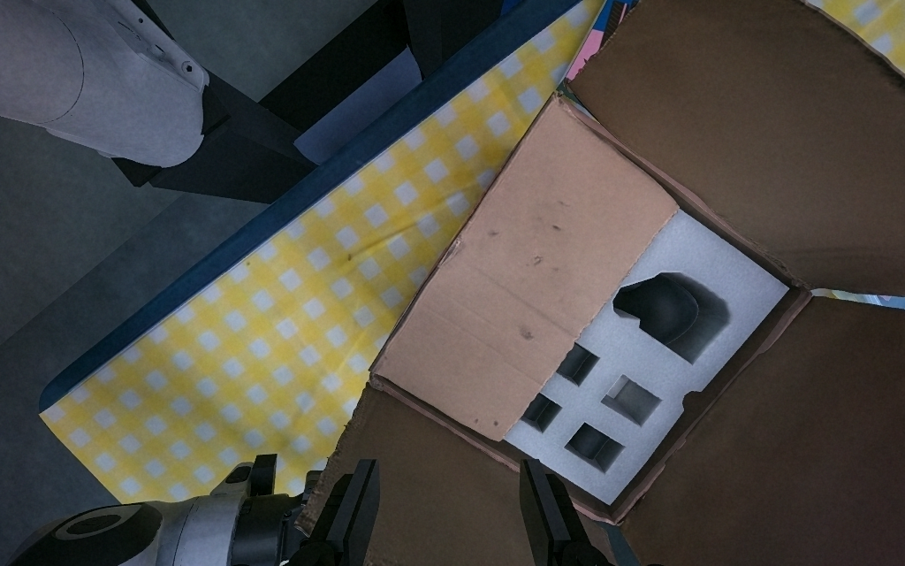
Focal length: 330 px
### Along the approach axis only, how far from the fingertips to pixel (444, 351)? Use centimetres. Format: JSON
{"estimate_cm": 20.1}

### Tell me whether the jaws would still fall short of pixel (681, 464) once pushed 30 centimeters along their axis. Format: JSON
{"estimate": false}

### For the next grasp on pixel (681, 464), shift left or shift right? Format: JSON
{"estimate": "right"}

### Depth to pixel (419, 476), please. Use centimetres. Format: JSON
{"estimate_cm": 27.1}

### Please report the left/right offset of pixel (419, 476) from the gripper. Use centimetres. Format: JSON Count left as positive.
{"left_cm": 2.6}

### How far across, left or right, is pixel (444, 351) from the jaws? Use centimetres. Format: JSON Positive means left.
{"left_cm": 0.7}

